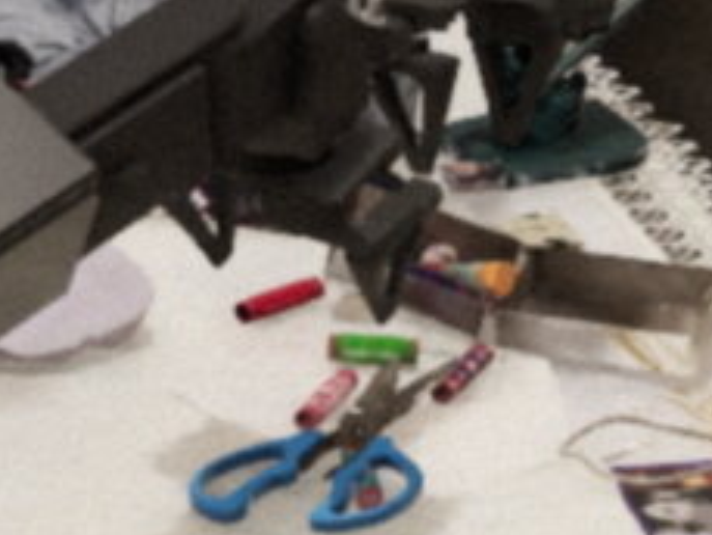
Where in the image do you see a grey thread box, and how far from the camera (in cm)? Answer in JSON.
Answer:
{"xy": [648, 331], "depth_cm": 319.8}

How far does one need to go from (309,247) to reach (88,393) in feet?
0.772

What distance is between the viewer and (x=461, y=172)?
11.002ft

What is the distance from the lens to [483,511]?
300.0 centimetres

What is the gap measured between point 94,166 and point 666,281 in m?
0.620

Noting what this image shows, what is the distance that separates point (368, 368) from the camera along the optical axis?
3.157 meters

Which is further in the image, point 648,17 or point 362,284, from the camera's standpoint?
point 648,17

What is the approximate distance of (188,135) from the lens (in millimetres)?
2776

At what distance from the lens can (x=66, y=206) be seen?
267.2 centimetres

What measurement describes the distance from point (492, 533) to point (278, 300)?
277 mm

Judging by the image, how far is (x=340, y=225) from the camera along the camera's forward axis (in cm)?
287.7

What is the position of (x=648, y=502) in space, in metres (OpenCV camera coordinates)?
(0.155, 0.125, 3.019)

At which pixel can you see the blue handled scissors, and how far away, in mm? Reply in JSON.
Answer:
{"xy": [374, 396], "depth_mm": 3084}

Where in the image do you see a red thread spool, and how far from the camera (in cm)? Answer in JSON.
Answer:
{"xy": [290, 297], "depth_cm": 320.4}

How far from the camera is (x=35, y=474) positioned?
301.8cm

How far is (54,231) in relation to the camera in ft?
8.787

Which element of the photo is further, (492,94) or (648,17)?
(648,17)

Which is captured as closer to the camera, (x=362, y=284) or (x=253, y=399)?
(x=362, y=284)

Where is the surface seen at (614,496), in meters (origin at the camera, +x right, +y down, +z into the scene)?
(0.136, 0.121, 2.993)

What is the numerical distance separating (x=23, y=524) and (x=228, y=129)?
28.2 cm
